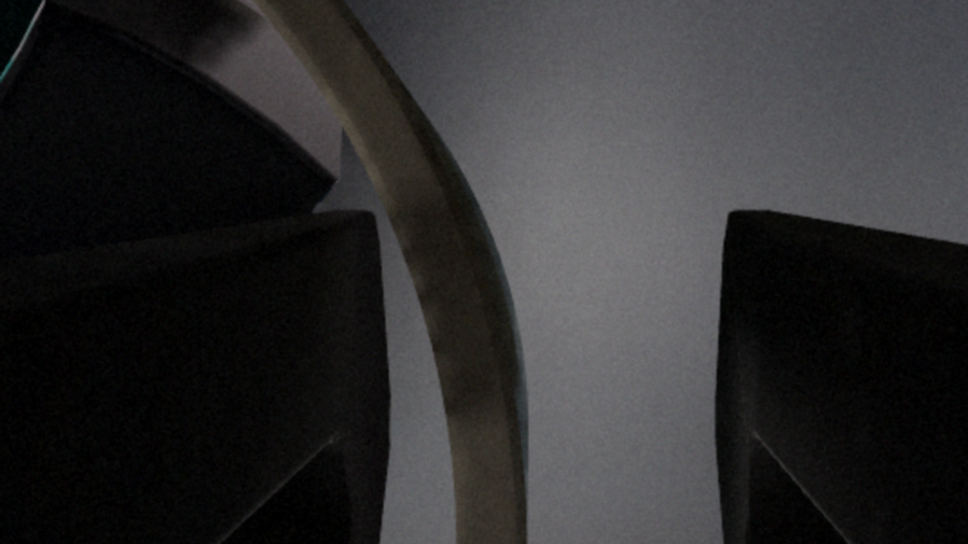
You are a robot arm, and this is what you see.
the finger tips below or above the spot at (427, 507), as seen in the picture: Above
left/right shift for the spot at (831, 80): Right 0.03 m
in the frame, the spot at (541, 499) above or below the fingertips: Below
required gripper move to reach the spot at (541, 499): Left 0.00 m, down 0.06 m, forward 0.07 m
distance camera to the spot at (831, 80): 0.15 m
